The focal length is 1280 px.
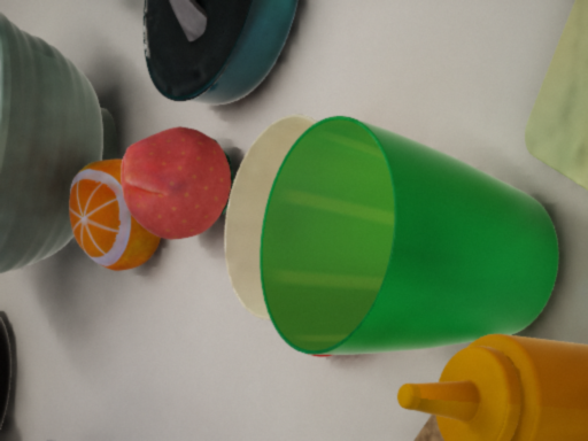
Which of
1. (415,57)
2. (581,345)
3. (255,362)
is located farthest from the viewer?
(255,362)

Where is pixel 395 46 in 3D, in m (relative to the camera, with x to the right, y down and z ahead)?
(0.042, -0.071, 0.526)

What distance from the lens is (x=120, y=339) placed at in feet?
2.312

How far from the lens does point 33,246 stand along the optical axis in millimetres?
710

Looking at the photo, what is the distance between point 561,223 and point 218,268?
0.758 ft

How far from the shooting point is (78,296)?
761 millimetres

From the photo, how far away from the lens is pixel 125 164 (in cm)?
60.2

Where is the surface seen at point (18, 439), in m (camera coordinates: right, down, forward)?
(-0.173, 0.138, 0.807)

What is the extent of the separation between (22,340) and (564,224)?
483mm

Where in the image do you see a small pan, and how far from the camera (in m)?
(252, 63), 0.592 m

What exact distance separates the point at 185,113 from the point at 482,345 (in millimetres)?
381

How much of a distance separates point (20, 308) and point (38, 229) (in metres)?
0.154

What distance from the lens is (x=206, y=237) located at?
0.639m

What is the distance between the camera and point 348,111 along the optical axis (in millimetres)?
548

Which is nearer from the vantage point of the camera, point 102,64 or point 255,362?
point 255,362

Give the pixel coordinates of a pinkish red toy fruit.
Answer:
(178, 162)

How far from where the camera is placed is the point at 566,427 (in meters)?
0.309

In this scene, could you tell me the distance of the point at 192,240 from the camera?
65.0 cm

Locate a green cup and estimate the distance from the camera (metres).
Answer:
[411, 270], 0.379 metres

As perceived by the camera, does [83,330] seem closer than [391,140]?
No
